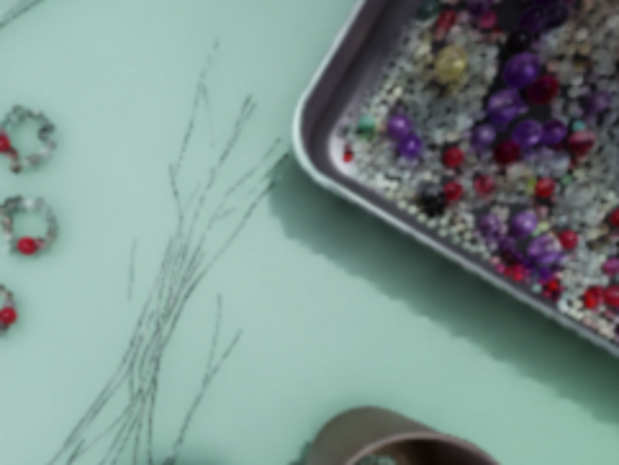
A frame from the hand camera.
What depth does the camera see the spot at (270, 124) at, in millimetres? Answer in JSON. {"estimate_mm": 215}
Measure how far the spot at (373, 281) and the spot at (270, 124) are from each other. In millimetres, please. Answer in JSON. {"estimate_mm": 83}
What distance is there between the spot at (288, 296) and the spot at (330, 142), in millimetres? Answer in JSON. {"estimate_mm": 70}
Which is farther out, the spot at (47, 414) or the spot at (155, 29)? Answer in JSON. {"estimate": "spot at (155, 29)"}
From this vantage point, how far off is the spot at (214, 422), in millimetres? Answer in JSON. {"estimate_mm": 189}
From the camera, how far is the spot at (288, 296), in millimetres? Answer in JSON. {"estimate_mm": 204}
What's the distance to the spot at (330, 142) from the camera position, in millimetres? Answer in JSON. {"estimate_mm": 216}
